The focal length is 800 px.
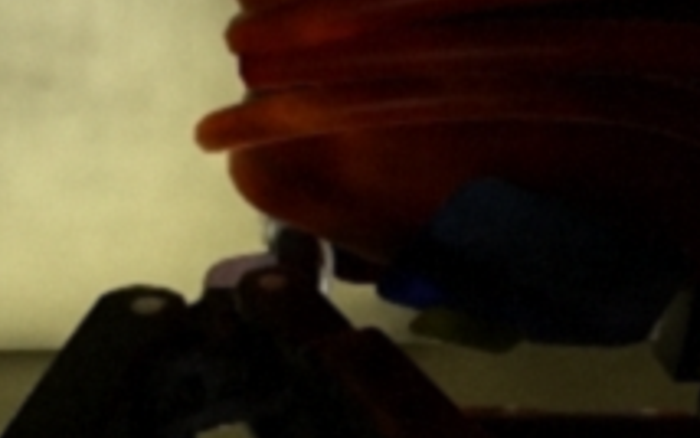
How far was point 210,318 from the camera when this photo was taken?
0.121 meters

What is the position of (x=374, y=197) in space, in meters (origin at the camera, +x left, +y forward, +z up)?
(-0.003, 0.116, 0.003)

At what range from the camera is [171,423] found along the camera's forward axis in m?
0.117

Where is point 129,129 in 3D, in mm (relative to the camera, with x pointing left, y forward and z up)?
(63, 222, 26)

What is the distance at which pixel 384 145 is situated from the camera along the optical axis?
0.105m

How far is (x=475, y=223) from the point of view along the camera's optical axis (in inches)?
4.24

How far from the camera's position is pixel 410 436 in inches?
3.36

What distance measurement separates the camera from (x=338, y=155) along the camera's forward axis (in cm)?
11.1

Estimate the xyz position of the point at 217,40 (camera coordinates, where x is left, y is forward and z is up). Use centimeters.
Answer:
(3.7, 21.3, 4.9)

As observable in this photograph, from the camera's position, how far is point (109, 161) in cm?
22.6

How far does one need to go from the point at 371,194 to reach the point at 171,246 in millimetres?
136

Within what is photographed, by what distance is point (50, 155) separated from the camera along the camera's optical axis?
224 mm

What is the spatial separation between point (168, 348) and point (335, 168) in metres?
0.034

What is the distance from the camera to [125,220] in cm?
23.4
